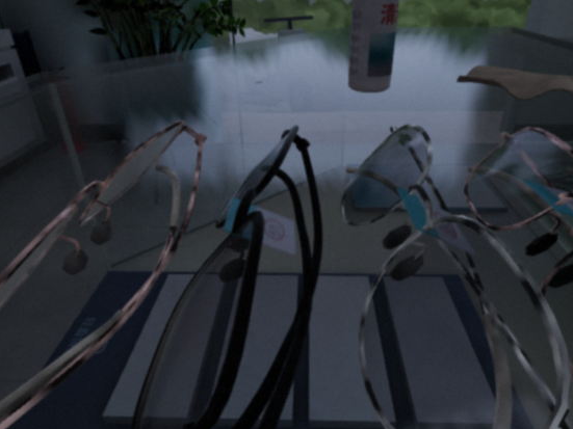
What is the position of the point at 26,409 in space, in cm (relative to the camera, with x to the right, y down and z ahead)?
(-4.3, 3.2, 6.9)

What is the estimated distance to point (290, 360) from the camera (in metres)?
0.080

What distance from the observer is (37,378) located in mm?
79

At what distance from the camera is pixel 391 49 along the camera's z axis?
265mm

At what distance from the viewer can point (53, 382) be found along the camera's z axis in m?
0.075

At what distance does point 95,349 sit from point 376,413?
0.057 metres

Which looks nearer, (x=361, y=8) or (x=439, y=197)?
(x=439, y=197)

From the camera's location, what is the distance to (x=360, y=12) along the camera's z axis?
25.4 centimetres

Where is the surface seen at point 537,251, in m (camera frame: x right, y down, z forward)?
(0.072, 0.011, 0.115)

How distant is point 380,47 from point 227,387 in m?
0.253

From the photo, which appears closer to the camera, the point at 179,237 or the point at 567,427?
the point at 567,427

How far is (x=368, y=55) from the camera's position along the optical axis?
0.864 ft

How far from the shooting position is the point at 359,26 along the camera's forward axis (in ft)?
0.848

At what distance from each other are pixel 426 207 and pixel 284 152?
4.4 centimetres

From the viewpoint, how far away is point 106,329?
0.093 metres

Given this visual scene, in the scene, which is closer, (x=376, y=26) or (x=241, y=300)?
(x=241, y=300)

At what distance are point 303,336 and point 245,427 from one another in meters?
0.023
